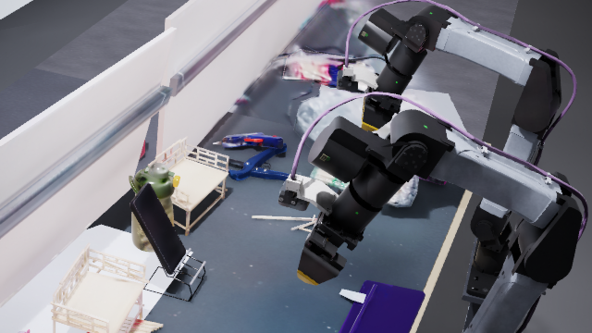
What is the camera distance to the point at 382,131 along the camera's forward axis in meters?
2.260

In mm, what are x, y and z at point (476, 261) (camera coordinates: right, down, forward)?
(363, 190, 1833)

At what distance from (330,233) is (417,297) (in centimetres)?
57.7

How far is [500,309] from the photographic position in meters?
1.306

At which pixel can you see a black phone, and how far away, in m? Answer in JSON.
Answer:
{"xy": [151, 220], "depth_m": 1.653}

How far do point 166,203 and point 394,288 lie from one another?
0.474 meters

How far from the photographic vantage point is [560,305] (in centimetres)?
300.7

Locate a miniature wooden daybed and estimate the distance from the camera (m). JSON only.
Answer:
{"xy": [86, 311], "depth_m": 1.530}

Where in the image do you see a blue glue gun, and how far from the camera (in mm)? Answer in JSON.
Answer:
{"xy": [233, 140], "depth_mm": 2172}

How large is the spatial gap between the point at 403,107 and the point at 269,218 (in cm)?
59.7

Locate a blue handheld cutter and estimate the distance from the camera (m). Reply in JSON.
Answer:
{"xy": [262, 173], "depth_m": 2.081}

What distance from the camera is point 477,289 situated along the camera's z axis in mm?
1777

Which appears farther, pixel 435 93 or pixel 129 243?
pixel 435 93

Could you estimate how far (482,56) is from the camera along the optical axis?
5.387 ft

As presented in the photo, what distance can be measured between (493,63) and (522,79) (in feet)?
0.194

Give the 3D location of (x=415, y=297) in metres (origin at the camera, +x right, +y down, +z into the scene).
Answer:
(0.230, 0.252, 1.757)

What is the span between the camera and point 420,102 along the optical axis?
2.419m

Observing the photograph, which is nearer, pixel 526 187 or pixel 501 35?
pixel 526 187

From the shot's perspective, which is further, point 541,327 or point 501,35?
point 541,327

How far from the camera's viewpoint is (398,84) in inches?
68.46

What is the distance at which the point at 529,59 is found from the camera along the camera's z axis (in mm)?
1601
